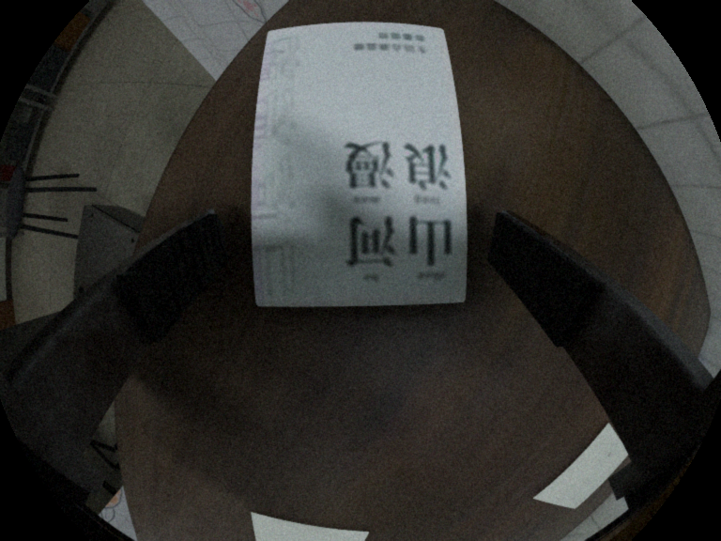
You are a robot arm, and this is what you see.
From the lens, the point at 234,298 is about 111 mm away.
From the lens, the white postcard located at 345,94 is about 99 mm away.
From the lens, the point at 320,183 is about 104 mm away.
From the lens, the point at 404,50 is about 95 mm away.
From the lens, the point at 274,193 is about 104 mm away.
